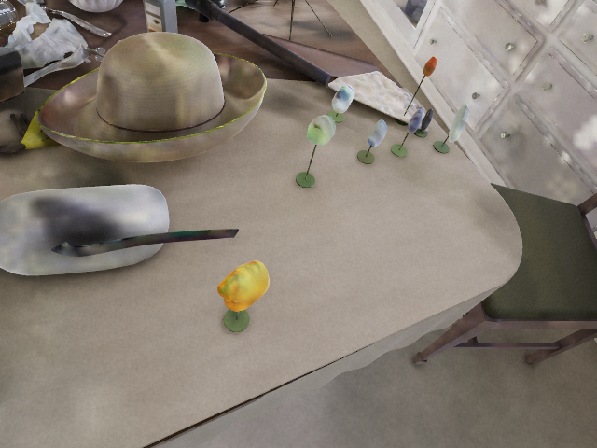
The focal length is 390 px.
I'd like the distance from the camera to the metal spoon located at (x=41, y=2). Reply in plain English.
Roughly 755mm.
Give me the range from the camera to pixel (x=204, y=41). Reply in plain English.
It's roughly 792mm from the lens.
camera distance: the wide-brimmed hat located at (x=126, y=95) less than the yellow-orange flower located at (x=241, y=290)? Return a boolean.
false
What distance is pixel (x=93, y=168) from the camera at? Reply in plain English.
It's 566mm away.
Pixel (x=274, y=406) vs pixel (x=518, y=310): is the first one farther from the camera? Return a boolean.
false
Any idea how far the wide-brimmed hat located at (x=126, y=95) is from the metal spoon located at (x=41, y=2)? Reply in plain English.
approx 446mm
